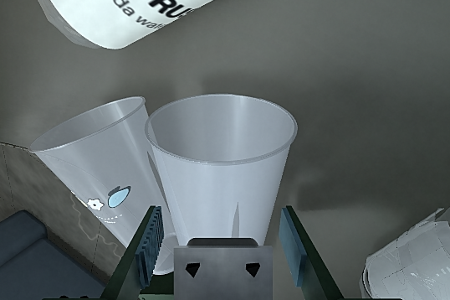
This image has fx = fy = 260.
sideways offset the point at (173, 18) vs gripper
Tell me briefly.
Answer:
Maybe 1 inch to the left.
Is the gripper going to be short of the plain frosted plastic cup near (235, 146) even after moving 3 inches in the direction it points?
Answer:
no
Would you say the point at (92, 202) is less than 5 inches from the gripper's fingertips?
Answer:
yes
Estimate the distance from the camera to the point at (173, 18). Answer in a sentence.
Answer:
Its depth is about 5 inches.
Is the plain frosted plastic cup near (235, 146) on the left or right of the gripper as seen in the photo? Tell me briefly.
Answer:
The plain frosted plastic cup near (235, 146)? right.
